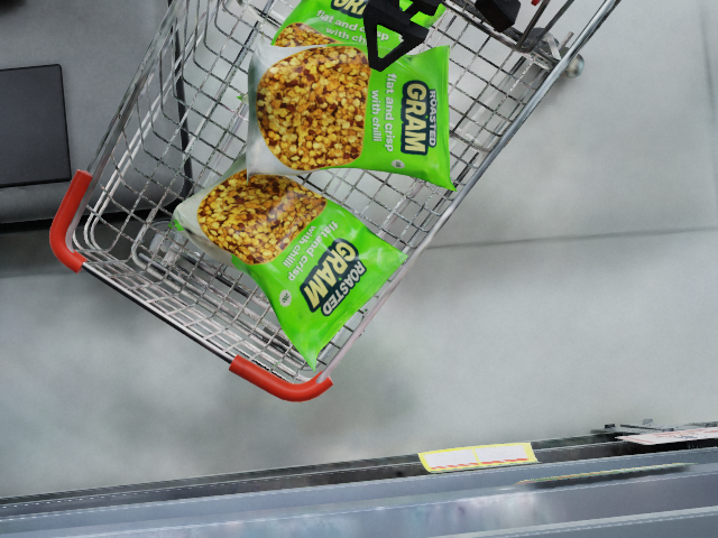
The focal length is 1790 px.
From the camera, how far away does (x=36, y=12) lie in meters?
2.258

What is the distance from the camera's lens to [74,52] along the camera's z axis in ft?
7.401

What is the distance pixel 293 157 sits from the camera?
1.902 metres

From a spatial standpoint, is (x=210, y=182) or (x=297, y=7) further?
(x=210, y=182)

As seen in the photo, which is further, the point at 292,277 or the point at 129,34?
the point at 129,34

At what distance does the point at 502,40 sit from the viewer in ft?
6.684

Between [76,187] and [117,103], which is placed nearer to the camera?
[76,187]

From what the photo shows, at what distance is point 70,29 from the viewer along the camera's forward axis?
225.8cm

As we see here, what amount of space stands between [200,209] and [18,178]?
0.385m

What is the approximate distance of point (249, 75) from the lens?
190.3 cm

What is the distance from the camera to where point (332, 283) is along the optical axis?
1926 mm

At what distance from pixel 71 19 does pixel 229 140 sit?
254 mm

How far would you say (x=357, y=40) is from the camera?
1969mm

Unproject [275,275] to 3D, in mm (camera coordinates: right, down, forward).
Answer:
(-89, 7, 1911)

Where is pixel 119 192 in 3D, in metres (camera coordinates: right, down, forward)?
(-0.301, -0.097, 2.249)

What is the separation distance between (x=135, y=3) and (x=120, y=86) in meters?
0.108

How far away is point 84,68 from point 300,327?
1.759ft
